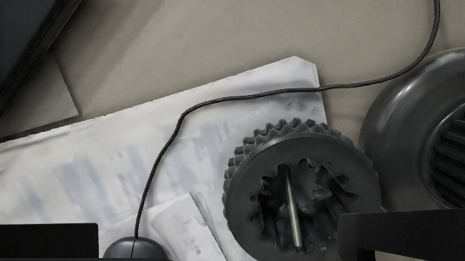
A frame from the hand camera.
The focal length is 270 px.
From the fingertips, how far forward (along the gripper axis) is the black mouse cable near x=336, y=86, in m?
Still 0.076 metres.
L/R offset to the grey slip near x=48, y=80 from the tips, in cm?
Estimate: 12.3 centimetres to the left.
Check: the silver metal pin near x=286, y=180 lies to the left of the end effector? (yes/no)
no
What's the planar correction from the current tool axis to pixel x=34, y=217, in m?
Move the gripper 0.149 metres to the left and 0.034 metres down.
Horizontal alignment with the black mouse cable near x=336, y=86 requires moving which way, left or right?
Right!
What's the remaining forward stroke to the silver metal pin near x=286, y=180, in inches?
3.2 inches ahead.
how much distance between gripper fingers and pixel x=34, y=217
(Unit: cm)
18.7 centimetres from the fingertips.
